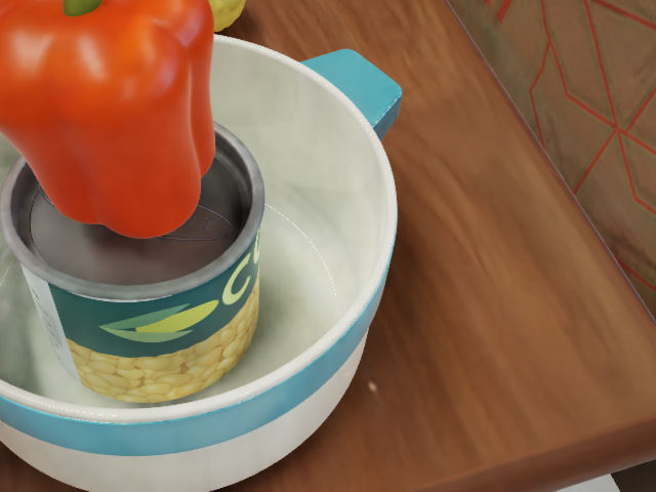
**Question:** Find the depth of the small can near (89, 333).
1. 206mm
2. 99mm
**Answer:** 1

**Question:** Relative to the camera, is the point at (257, 81) farther off than the point at (147, 309)?
1. Yes
2. No
**Answer:** 1

**Question:** From the camera, how far is the point at (250, 210)?
1. 105mm
2. 210mm
3. 148mm
**Answer:** 2

**Question:** The point at (598, 39): how much farther than the point at (201, 4)?
1. 22mm
2. 78mm
3. 146mm
4. 42mm
**Answer:** 3

